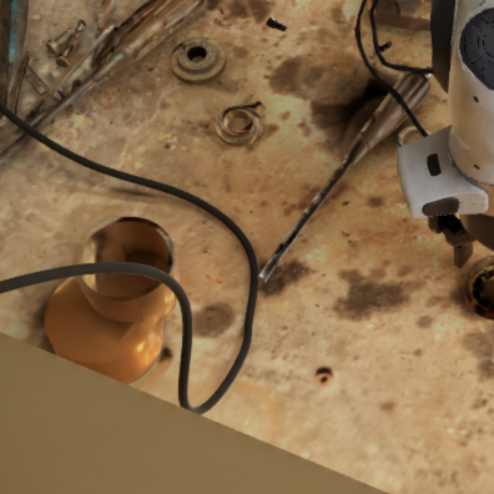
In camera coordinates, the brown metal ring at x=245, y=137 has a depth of 1.6 m.
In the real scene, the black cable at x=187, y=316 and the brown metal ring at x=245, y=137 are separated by 0.5 m, point to point.
